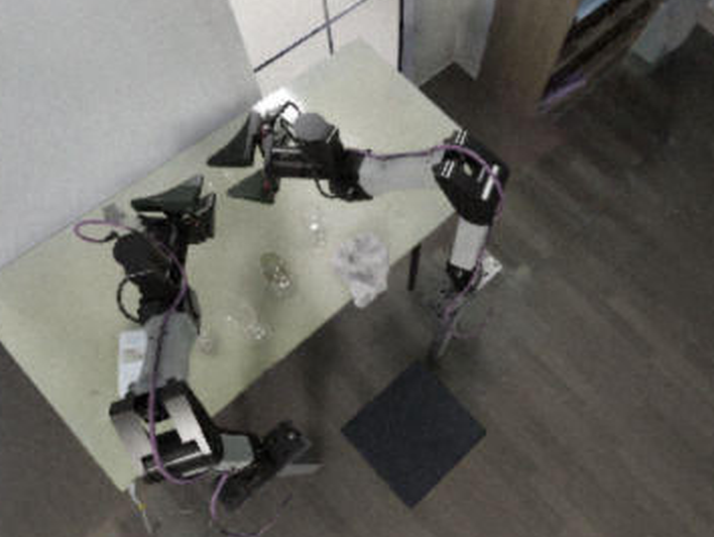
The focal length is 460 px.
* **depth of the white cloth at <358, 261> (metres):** 1.09
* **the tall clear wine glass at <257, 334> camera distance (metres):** 1.07
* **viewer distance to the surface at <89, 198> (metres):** 1.24
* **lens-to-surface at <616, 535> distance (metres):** 1.44
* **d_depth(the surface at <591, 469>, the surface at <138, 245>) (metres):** 0.79
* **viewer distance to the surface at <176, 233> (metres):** 0.83
